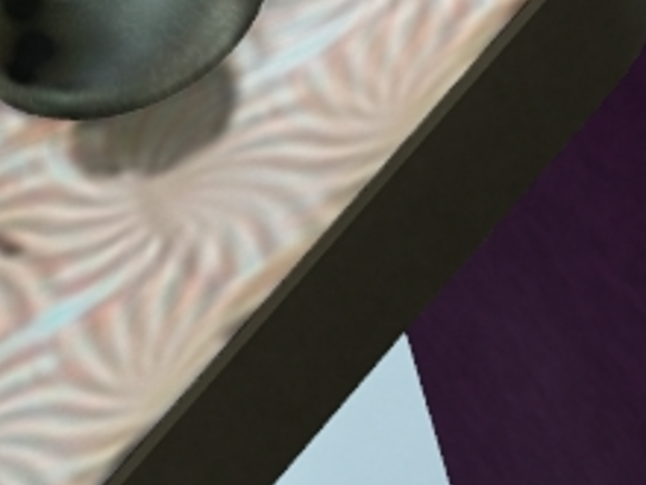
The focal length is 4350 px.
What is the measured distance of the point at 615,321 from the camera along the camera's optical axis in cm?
79.1

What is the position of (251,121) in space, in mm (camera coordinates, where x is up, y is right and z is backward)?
(11, -7, -403)

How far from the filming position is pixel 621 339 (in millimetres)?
794

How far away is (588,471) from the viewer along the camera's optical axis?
852 millimetres

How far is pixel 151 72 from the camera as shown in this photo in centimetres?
40.7

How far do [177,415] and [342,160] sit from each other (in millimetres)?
30

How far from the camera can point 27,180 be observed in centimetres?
40.6

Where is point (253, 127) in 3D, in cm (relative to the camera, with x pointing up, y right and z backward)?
(1.1, -0.6, -40.3)

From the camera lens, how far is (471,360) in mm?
870

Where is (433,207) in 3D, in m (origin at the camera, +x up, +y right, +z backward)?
(0.003, 0.010, -0.402)

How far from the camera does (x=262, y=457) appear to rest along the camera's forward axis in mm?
396

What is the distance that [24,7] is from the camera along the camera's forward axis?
1.355 ft

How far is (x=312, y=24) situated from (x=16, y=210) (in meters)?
0.03

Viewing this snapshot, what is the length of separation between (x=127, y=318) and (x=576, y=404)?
448mm

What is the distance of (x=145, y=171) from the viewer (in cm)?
40.3
